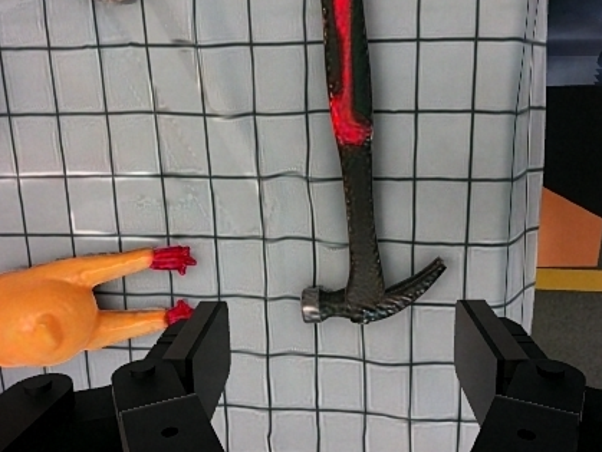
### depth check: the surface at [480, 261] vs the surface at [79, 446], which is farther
surface at [480, 261]

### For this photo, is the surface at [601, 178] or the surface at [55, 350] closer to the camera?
surface at [55, 350]

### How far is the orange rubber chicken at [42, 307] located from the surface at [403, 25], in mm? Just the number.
311

